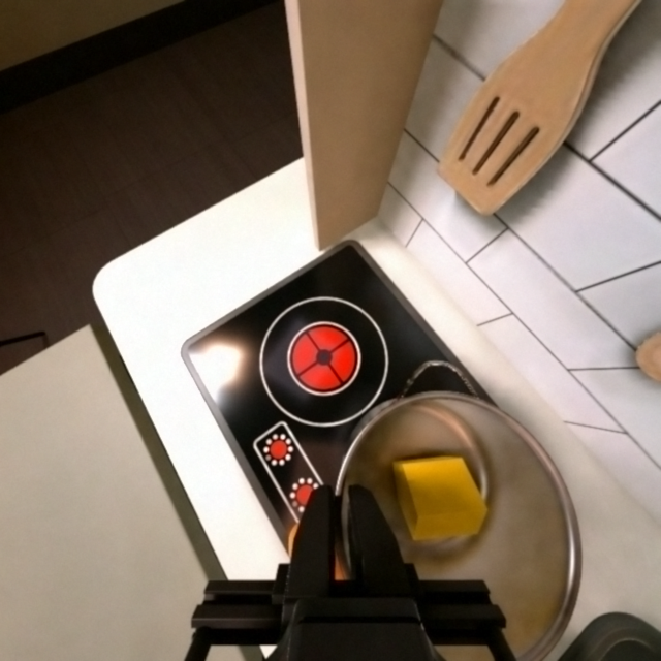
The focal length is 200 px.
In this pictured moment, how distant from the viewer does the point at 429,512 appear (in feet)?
0.36

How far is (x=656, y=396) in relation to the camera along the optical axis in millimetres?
106

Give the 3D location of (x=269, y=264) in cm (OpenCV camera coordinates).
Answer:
(-5.9, -6.3, 19.4)

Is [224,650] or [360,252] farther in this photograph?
[224,650]

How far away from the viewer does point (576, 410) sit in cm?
14.8

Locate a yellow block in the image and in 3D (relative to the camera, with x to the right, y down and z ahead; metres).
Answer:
[431, 504], at (0.056, 0.097, 0.112)

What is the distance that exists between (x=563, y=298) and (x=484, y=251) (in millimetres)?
50

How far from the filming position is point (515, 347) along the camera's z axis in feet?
0.52

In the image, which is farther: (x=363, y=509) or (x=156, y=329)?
(x=156, y=329)

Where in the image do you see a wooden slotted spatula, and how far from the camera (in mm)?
(557, 92), 65 mm

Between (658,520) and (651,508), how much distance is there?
1.0 cm

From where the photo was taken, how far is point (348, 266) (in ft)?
0.62

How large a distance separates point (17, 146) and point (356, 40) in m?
1.87

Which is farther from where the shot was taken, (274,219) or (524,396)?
(274,219)

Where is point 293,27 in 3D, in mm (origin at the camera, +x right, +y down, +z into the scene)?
(-13, -109, 72)

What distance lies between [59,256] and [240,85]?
46.30 inches

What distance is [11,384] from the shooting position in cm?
27.9

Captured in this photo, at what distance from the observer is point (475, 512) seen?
0.361ft

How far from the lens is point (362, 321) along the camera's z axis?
17.7 cm
